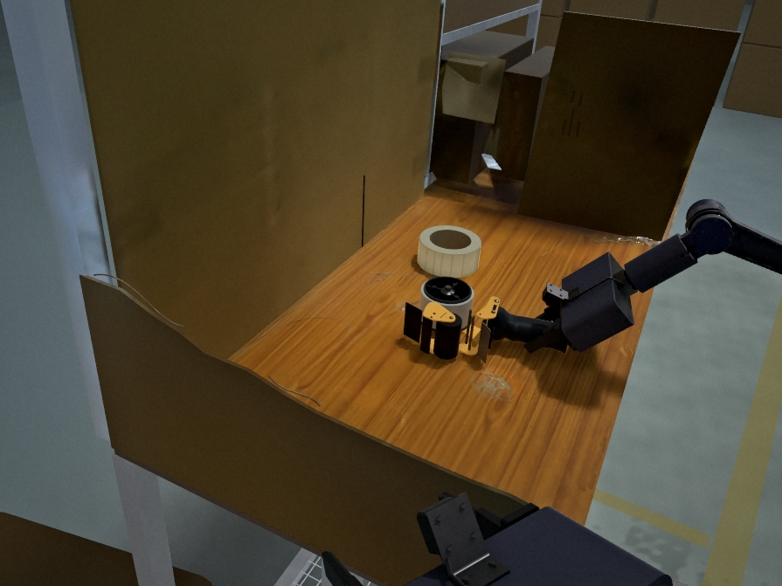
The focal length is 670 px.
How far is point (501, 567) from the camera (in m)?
0.350
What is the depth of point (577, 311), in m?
0.912
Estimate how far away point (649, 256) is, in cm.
89.5
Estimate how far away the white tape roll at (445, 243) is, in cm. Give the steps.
True span: about 11.1 cm
Opposite edges: (418, 249), (480, 253)
Apparent span = sqrt((480 - 418)^2 + (253 - 249)^2) = 62 px
Distance from the camera = focal length * true span / apparent span = 670 * 11.1 / 62 = 120.0 cm
